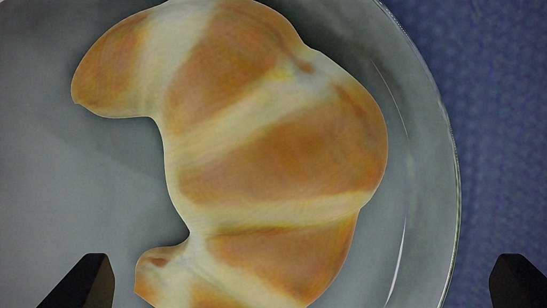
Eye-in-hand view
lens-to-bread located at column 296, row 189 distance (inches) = 5.1
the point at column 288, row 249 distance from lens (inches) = 5.5
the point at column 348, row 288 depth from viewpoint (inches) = 7.0
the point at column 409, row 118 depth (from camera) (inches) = 6.5
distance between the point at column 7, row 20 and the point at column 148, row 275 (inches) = 3.4
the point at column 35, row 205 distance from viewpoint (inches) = 6.3
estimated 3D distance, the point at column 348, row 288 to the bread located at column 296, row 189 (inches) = 2.6
